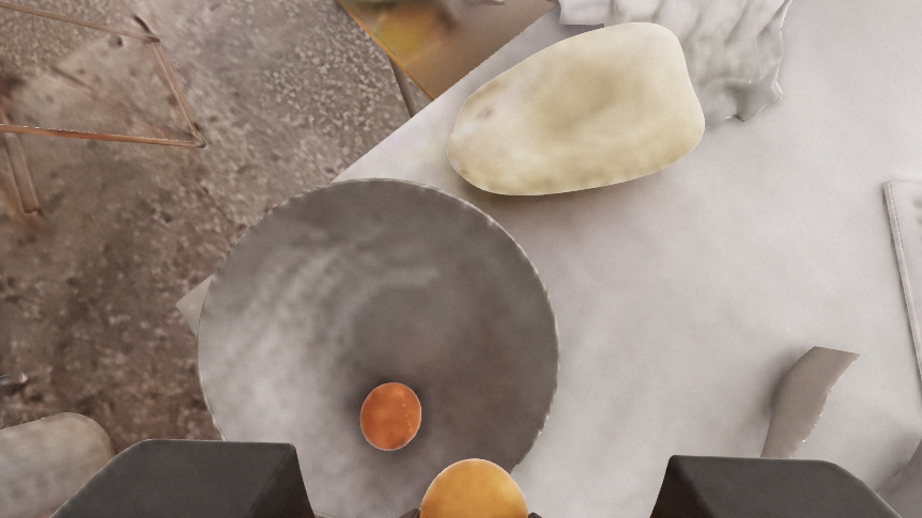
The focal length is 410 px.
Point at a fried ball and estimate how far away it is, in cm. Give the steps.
Pixel: (381, 410)
Opposite edges: (360, 416), (421, 416)
Span in the image = 421 - 360 = 61 px
Physical span ~ 3.4 cm
Depth = focal length * physical span / span in the image = 410 * 3.4 / 61 = 22.9 cm
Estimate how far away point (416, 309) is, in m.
0.261
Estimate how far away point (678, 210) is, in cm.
28.7
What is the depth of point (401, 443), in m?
0.231
